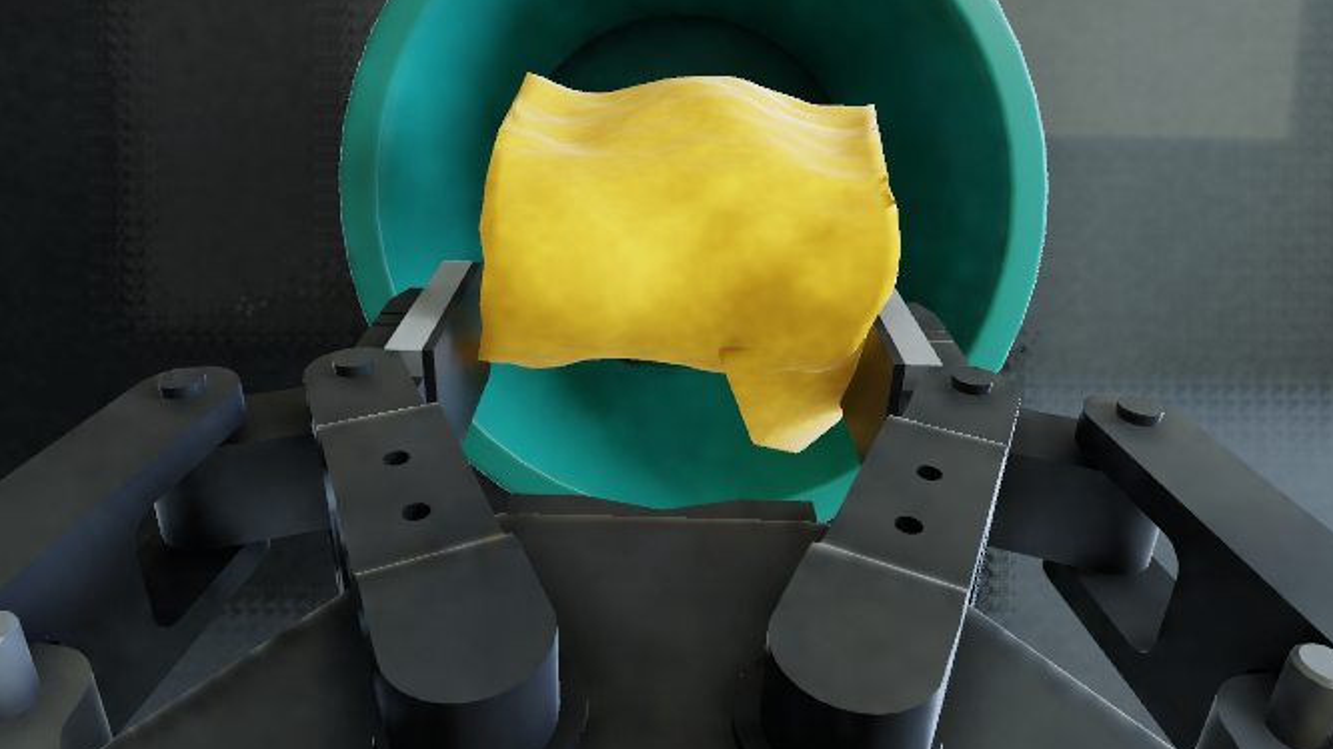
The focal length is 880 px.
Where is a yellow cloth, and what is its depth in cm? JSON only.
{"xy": [621, 267], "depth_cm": 12.3}
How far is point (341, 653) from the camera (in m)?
0.068
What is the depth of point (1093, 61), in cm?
30.1
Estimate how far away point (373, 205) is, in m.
0.201
